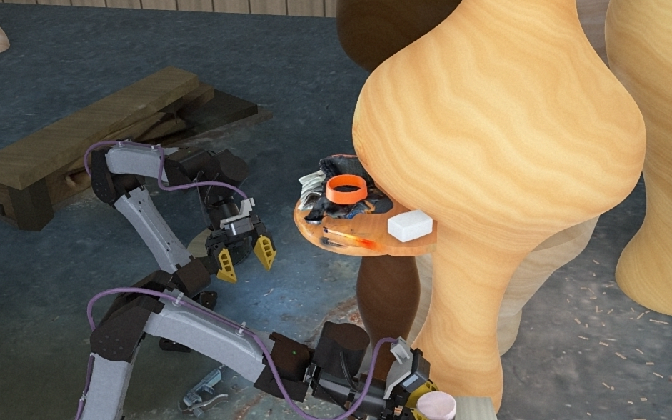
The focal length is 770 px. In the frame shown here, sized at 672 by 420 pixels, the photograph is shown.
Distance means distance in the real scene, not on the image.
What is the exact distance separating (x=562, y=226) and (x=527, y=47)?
281 millimetres

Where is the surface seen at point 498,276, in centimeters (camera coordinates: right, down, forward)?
(28.6, 11.6, 134.6)

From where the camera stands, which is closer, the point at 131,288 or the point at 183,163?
the point at 131,288

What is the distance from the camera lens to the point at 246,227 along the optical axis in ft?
4.558

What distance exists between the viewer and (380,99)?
3.912ft

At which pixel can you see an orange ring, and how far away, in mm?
(350,198), 1214 mm

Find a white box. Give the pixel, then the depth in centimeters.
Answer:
(423, 223), 117.2 centimeters

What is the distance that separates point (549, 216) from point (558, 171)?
7.6 cm

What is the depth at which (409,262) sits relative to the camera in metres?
1.309

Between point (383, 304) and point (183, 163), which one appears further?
point (183, 163)

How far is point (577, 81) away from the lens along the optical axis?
1.137 m

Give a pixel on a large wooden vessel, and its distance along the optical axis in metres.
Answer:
(499, 94), 1.108 metres

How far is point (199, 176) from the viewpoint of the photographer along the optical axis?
4.818 feet

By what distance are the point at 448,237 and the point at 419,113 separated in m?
0.245

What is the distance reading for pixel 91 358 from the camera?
1216 millimetres

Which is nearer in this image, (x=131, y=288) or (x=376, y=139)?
(x=131, y=288)

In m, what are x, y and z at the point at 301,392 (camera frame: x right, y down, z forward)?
(-0.051, 0.267, 1.131)

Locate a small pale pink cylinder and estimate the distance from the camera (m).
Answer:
(438, 406), 1.146 m

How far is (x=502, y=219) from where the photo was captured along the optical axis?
1.143 m

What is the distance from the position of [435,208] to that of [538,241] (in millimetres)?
225

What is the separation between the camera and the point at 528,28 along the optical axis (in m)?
1.142
